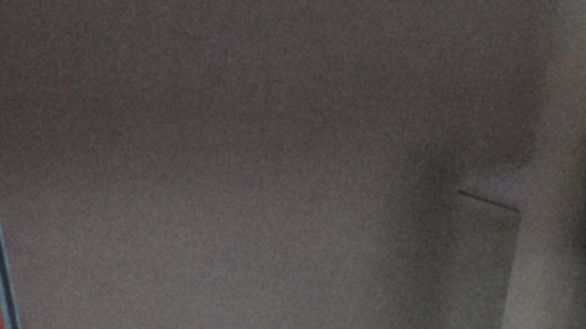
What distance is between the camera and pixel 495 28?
0.069 meters

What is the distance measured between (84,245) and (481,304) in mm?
48

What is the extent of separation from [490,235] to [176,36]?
42 mm

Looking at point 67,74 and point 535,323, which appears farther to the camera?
point 535,323

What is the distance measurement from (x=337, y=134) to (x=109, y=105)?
0.024 meters

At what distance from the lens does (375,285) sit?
0.080 meters

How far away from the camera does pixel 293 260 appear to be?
7.7 cm

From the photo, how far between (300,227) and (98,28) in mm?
31

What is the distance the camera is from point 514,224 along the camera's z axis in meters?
0.078

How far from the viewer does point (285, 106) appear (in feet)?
0.228

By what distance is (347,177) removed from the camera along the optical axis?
0.074 m

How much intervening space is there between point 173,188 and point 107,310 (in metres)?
0.018

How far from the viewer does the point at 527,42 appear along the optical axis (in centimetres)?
7.0

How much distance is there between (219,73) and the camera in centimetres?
6.7

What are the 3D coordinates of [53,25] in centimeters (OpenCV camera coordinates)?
(-2.3, -1.4, 6.3)

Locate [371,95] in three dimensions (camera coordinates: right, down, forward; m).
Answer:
(0.008, -0.007, 0.070)

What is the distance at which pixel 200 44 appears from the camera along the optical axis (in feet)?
0.216

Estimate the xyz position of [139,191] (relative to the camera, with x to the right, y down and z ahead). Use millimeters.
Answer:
(-17, 3, 71)

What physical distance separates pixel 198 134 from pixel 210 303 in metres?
0.022
